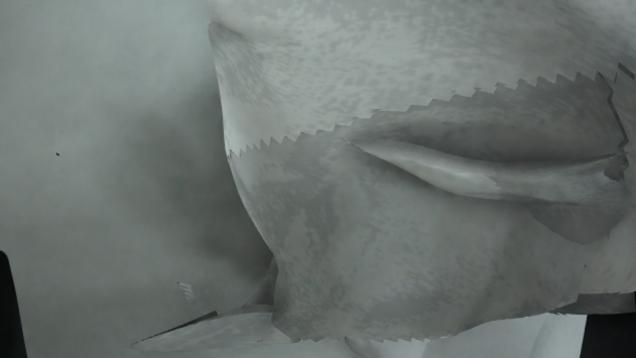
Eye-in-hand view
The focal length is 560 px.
Query: How far does the camera sit from pixel <511, 137>, in cm?
Result: 7.8
Query: Does pixel <69, 119> appear closer to the camera than pixel <241, 21> in this picture?
Result: no
Query: between pixel <612, 39> and pixel <457, 264> which is further from camera
Result: pixel <457, 264>
Query: Depth of pixel <469, 265> from the viewer, in cm?
Result: 9.0
Query: What's the straight distance from pixel <511, 137> over to pixel <469, 265>, in cm?
Result: 2.3
Query: Compute the norm of the vector from pixel <391, 227> to pixel <241, 21>. (in cm)
Result: 4.2
Query: How much distance separates the camera from pixel <391, 227>, in cm?
Result: 9.6
Query: Judging from the image, how far is pixel <69, 119> from pixel <612, 39>, in cm?
Result: 15.9
